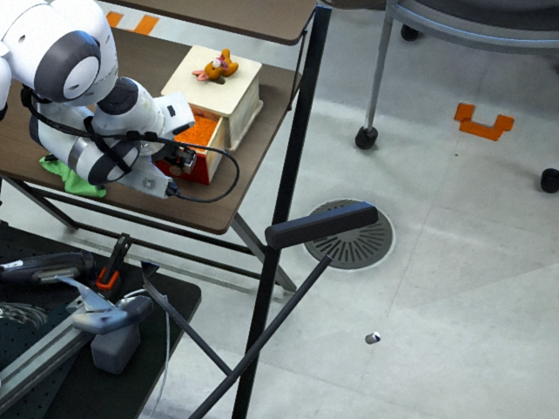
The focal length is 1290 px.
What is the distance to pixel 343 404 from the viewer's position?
9.658 ft

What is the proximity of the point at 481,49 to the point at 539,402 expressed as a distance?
84.8 cm

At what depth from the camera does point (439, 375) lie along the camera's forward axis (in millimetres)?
2997

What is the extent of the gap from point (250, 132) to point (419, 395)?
0.814 metres

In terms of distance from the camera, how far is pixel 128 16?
3.818m

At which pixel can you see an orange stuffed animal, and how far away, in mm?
(215, 70), 2448 mm

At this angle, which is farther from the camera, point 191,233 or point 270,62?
point 270,62

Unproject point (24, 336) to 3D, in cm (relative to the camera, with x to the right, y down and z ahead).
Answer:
(-42.8, 21.3, 215.4)

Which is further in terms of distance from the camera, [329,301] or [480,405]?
[329,301]

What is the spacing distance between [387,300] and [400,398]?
0.282 metres

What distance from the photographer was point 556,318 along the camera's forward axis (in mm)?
3106

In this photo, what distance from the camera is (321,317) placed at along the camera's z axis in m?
3.104

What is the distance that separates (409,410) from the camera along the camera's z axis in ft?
9.627

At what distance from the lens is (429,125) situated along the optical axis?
3.531m

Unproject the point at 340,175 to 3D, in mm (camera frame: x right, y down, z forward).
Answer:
(160, -90, 3407)

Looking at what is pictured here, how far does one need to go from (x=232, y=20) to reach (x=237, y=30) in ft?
0.084

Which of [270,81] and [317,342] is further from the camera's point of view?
[317,342]

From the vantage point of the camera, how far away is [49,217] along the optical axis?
3.306m
